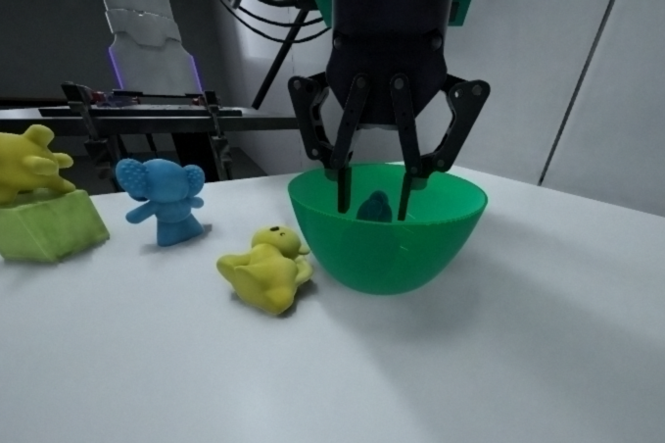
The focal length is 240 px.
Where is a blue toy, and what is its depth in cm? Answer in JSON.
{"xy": [175, 224], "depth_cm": 25.9}
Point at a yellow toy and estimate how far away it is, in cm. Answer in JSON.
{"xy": [274, 289], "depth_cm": 17.4}
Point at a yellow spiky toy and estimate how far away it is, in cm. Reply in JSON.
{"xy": [36, 167], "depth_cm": 20.5}
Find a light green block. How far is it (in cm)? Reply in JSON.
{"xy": [20, 229], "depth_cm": 21.2}
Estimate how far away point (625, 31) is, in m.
0.361
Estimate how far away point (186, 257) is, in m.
0.242
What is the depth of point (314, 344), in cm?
15.8
